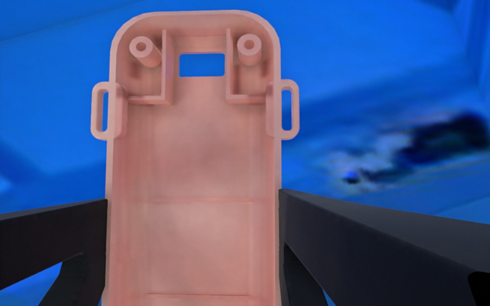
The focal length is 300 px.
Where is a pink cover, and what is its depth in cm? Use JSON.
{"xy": [159, 138], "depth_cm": 8.2}
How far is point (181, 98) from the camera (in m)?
0.082
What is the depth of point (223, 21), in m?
0.077
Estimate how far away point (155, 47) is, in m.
0.076
